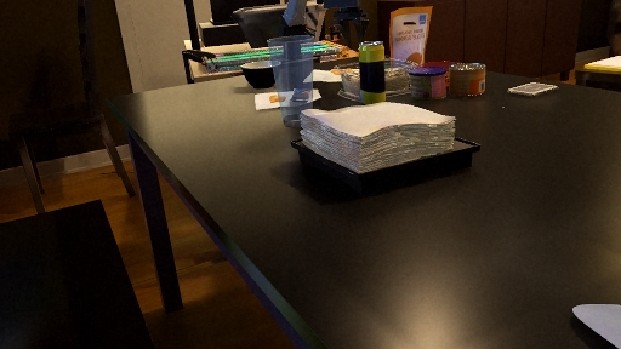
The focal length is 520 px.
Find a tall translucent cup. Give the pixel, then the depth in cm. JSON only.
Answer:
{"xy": [289, 56], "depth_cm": 100.8}

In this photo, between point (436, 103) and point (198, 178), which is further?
point (436, 103)

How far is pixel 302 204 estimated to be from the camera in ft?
2.369

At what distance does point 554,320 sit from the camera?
454 mm

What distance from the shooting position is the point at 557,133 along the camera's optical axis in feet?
3.008

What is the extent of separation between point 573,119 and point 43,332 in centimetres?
107.4

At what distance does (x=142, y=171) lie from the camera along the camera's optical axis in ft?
5.156

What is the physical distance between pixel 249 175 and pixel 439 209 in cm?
31.9

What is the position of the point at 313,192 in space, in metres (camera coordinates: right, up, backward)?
(0.004, -0.026, -0.759)

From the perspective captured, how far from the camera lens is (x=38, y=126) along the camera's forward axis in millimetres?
2430

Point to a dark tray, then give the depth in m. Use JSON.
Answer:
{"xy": [363, 187], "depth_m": 0.729}

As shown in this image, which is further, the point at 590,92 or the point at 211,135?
the point at 590,92

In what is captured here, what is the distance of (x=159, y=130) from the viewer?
1.143m

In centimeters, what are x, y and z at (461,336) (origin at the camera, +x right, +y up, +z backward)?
(12.9, -13.9, -44.4)

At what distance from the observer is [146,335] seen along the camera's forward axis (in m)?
0.936

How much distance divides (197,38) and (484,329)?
6.128ft

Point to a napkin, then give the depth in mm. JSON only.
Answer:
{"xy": [393, 113], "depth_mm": 792}

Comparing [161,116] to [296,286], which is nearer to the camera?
[296,286]

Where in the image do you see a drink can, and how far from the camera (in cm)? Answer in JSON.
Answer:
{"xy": [369, 90], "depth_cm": 115.0}

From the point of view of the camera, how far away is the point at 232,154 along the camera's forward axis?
37.33 inches

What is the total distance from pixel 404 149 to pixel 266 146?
32.1 cm

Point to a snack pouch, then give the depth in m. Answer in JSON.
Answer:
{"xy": [414, 32], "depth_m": 1.377}
